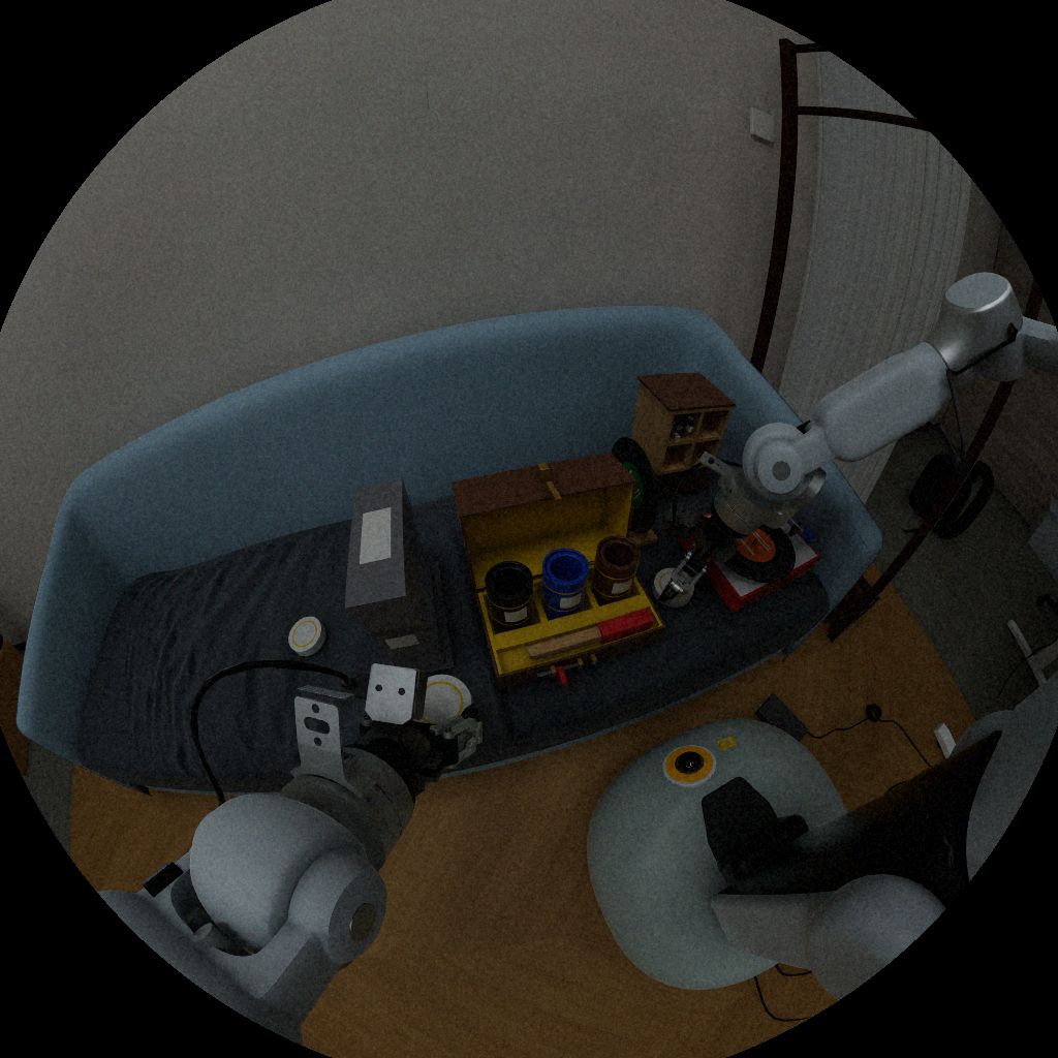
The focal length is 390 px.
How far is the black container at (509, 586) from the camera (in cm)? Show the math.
Physical span ≈ 9.8 cm
Opposite edges: (505, 561), (517, 628)
Apparent span = sqrt((517 - 505)^2 + (628 - 561)^2) = 68 px
Distance = focal length * physical span / apparent span = 390 * 9.8 / 68 = 56.2 cm
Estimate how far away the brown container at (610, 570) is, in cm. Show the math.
Physical span ≈ 6.3 cm
Opposite edges: (593, 568), (635, 575)
Apparent span = sqrt((635 - 593)^2 + (575 - 568)^2) = 43 px
Distance = focal length * physical span / apparent span = 390 * 6.3 / 43 = 57.1 cm
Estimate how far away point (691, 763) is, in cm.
55.4
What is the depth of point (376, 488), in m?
0.524
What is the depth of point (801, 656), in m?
0.896
